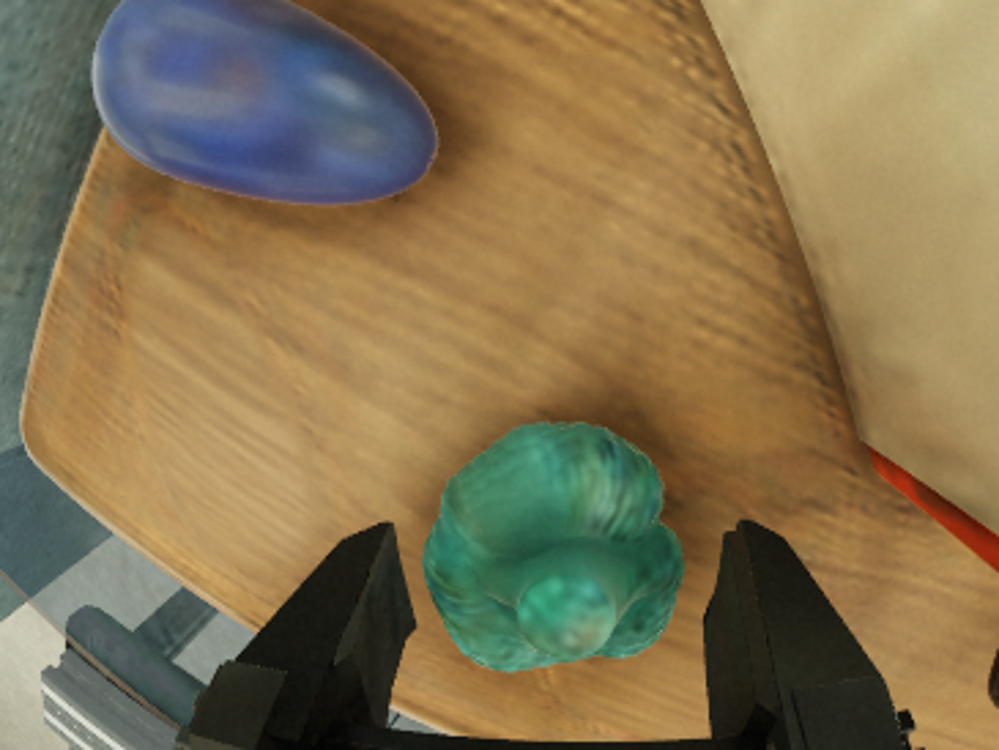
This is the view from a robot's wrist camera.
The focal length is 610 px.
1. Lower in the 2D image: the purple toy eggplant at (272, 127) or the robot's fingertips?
the robot's fingertips
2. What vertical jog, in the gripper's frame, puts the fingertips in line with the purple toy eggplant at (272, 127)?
7.6 cm up
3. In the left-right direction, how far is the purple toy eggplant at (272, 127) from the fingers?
4.3 cm left
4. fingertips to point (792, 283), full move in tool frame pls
4.7 cm right, 4.1 cm up, 3.7 cm forward
